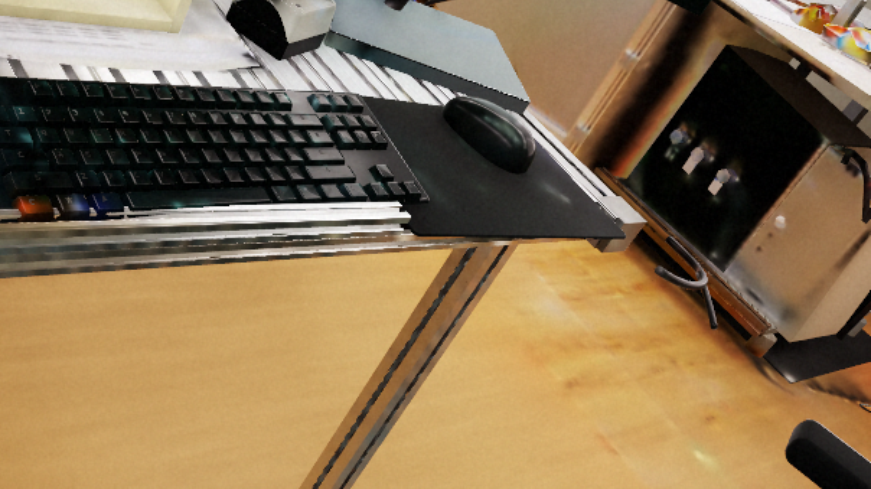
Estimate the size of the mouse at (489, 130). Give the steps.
Real span ≈ 10.0 cm
Opposite edges: (447, 102), (533, 159)
Apparent span = √((533 − 447)² + (159 − 102)²) = 103 px
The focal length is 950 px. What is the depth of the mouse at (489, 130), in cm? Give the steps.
Depth = focal length × real span / apparent span = 950 × 10.0 / 103 = 92.2 cm
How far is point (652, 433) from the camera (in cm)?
198.3
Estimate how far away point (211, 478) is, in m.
1.415
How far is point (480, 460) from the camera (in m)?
1.694
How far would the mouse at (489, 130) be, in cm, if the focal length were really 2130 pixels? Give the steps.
Depth = focal length × real span / apparent span = 2130 × 10.0 / 103 = 206.8 cm
